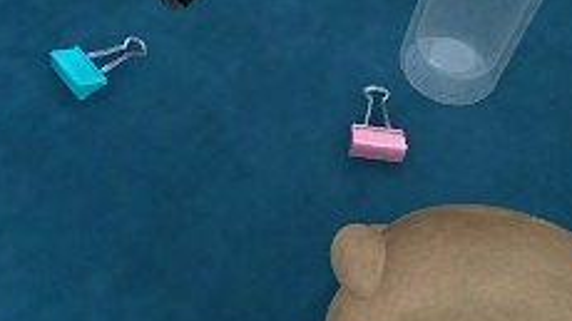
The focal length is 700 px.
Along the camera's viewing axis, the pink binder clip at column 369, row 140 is 0.404 meters out.
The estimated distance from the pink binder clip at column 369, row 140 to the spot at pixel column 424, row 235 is 0.126 meters.
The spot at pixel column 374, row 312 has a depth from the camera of 0.267 meters.
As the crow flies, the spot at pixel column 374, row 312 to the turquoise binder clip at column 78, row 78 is 0.228 meters.
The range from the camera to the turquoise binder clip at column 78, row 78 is 0.401 meters.
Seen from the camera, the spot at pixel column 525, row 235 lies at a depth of 0.272 meters.
